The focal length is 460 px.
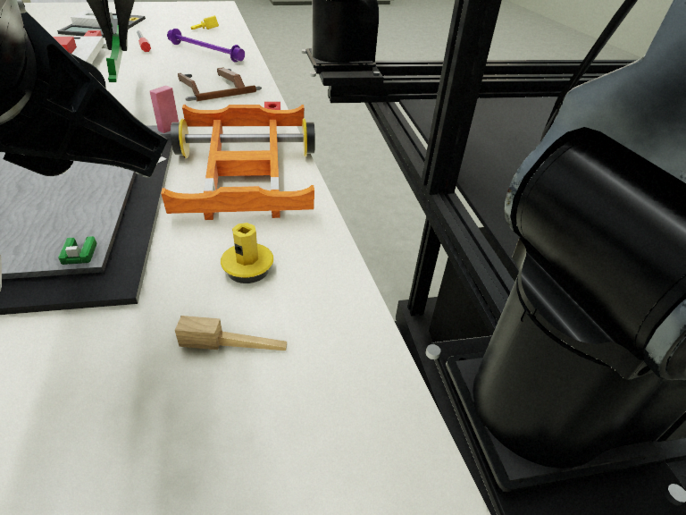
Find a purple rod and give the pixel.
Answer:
(235, 52)

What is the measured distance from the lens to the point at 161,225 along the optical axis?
0.434m

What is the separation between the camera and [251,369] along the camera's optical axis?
1.039ft

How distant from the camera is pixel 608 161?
17.2cm

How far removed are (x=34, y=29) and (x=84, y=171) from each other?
1.052 feet

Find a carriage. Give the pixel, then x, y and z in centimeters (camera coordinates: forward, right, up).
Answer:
(248, 112), at (53.3, -10.9, 16.8)

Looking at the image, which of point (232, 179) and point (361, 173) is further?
point (361, 173)

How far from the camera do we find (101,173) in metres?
0.470

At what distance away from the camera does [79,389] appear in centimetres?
29.8

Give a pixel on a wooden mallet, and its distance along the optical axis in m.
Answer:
(188, 327), 0.318 m

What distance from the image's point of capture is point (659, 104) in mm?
146

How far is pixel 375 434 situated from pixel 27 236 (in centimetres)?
33.1

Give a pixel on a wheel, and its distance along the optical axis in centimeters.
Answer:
(252, 268), 37.6 centimeters

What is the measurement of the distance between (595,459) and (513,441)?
0.044 metres

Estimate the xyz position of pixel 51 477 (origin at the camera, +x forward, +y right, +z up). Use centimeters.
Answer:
(25.6, -16.2, -12.2)

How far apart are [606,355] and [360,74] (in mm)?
592

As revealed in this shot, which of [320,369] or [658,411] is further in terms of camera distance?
[320,369]

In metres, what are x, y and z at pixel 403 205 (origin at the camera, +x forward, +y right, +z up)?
(1.836, 0.241, 0.209)

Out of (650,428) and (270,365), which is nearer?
(650,428)

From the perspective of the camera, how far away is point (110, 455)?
0.875 ft

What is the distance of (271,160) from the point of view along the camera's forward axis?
0.485 meters
